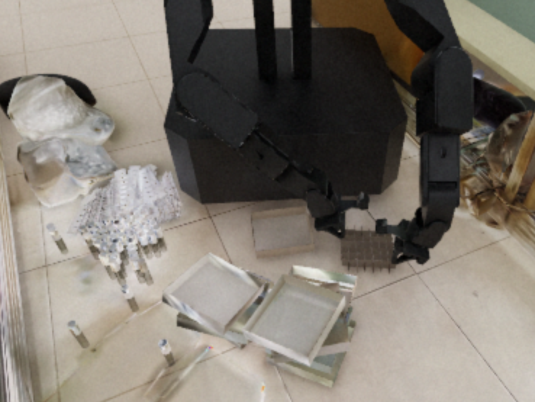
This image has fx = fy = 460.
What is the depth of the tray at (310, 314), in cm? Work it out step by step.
True span ~ 14.8 cm
Opposite edges: (261, 301), (329, 331)
Apparent span = sqrt((329 - 261)**2 + (331 - 301)**2) = 74 px
Depth = focal length * true span / apparent span = 460 * 14.8 / 74 = 92.0 cm
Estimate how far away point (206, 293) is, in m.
0.93
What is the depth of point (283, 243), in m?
1.19
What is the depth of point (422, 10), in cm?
93.1
